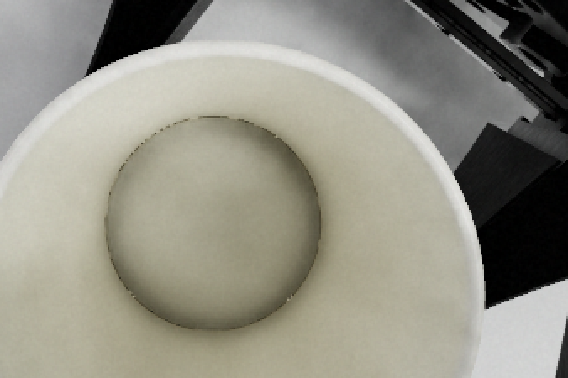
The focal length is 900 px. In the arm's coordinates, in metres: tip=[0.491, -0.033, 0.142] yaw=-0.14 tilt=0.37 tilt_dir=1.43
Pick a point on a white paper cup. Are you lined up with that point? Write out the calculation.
White paper cup: at (222, 266)
Spot straight below the gripper: (205, 227)
Offset right in the image ≈ 0.004 m
Offset up in the image ≈ -0.009 m
Image right, in the arm's axes = (cos(yaw), sin(yaw)) = (cos(-0.14), sin(-0.14)) = (0.990, -0.140)
Image up, in the arm's axes = (-sin(yaw), cos(yaw)) = (0.140, 0.990)
Move = offset right · image right + offset up · image up = 0.004 · (0.990, -0.140) + (-0.009) · (0.140, 0.990) = (0.003, -0.009) m
New position = tip + move = (0.491, -0.033) + (0.003, -0.009) = (0.494, -0.042) m
Distance to move = √(0.003² + (-0.009)²) = 0.009 m
Lined up (within 0.02 m)? 0.009 < 0.02, so yes
